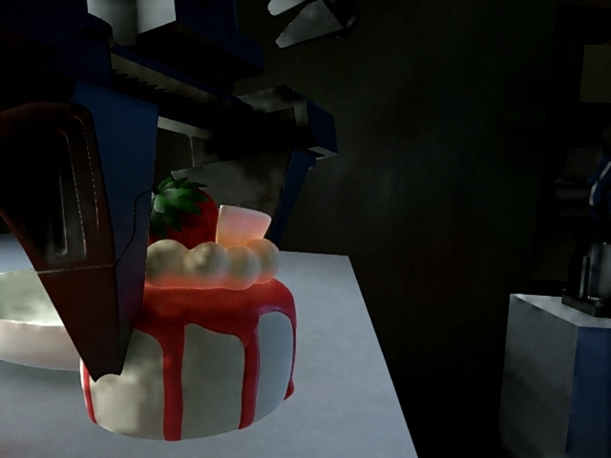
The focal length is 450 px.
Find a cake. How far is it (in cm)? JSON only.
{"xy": [199, 348], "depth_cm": 11.8}
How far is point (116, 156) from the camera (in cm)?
10.0
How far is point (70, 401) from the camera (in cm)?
19.5
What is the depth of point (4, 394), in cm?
19.7
